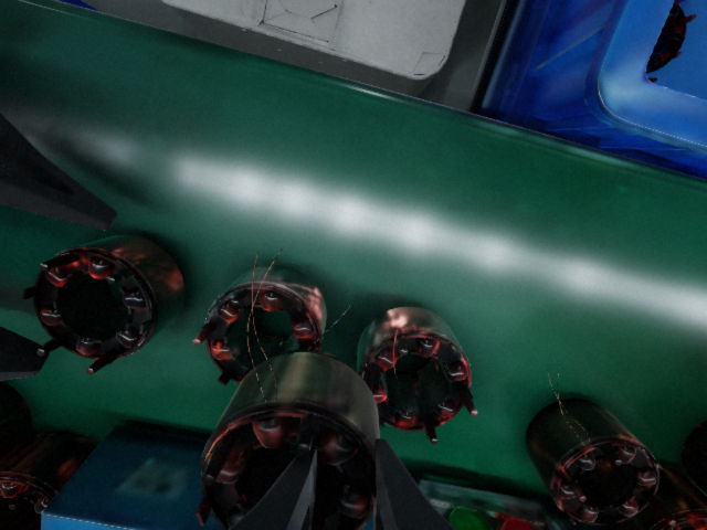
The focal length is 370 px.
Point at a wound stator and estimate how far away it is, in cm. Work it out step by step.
Position in the image: (608, 472)
Opposite edges: (556, 504), (641, 442)
Span in pixels = sqrt((641 - 556)**2 + (504 - 442)**2) = 105 px
Actual span ~ 4.8 cm
Distance from the camera = focal length * actual span / span in pixels = 370 * 4.8 / 105 = 16.9 cm
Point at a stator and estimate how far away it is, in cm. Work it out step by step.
Position in the image: (440, 400)
Opposite edges: (391, 308), (436, 427)
Span in pixels = sqrt((436 - 391)**2 + (427 - 308)**2) = 127 px
Actual span ~ 5.5 cm
Distance from the camera = focal length * actual span / span in pixels = 370 * 5.5 / 127 = 16.0 cm
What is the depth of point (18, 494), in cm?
17.1
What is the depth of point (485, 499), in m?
0.197
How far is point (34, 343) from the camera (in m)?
0.158
